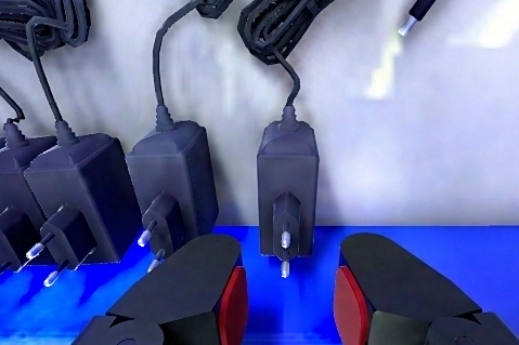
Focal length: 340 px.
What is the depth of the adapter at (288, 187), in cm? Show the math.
Actual span ≈ 9.1 cm
Opposite edges: (288, 105), (288, 274)
Span in the image = 274 − 105 = 169 px
Distance = focal length × actual span / span in the image = 340 × 9.1 / 169 = 18.3 cm
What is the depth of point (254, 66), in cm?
20.1
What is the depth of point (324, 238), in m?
0.24
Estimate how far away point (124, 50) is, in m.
0.20
